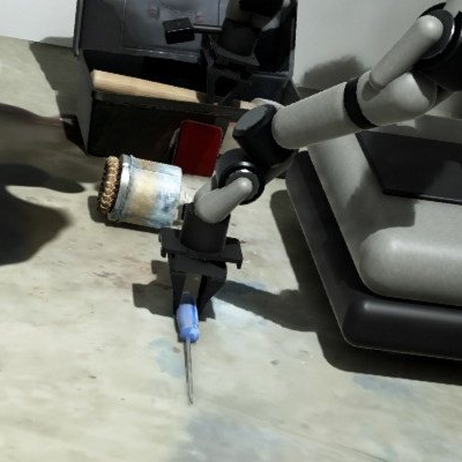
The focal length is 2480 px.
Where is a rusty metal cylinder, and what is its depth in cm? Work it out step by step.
Position in the image: (146, 189)
Edges: (140, 225), (151, 161)
Size in pixels = sqrt((151 - 140)^2 + (225 - 161)^2) = 65 px
True size ≈ 8.7 cm
Distance = focal length * true size / size in pixels = 2480 * 8.7 / 65 = 331.9 cm
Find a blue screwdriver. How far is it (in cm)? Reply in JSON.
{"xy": [191, 317], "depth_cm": 309.5}
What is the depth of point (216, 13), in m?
3.78
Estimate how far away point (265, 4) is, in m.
3.54
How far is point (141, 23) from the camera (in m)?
3.76
